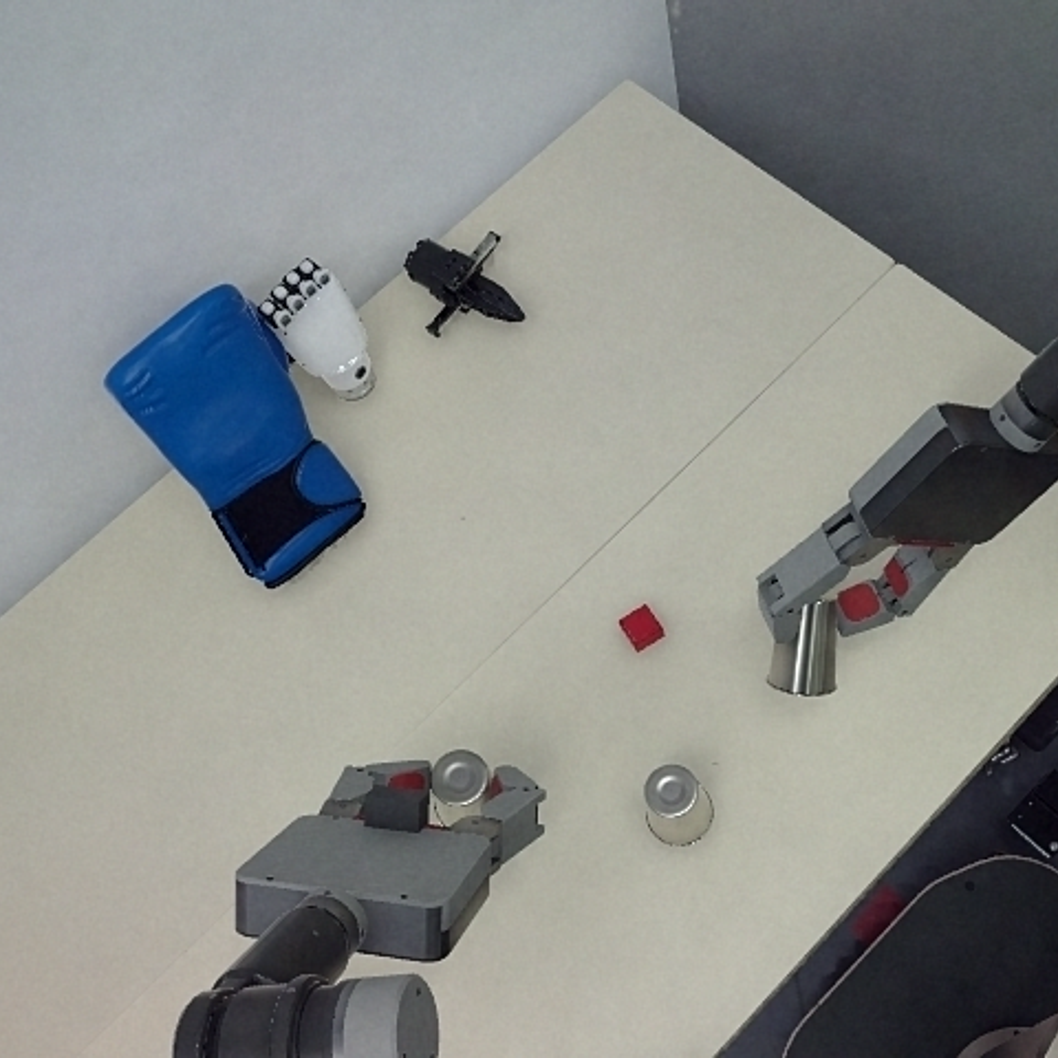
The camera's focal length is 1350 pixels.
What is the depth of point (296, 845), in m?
0.912
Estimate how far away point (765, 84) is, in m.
1.668
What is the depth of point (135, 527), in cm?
141.0
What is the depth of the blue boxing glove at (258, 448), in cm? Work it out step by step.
Actual span ≈ 26.6 cm
Opposite edges: (162, 324), (332, 544)
Apparent span = √((332 − 162)² + (544 − 324)²) = 278 px
Distance from the camera = focal length × actual span / apparent span = 1350 × 26.6 / 278 = 129.2 cm
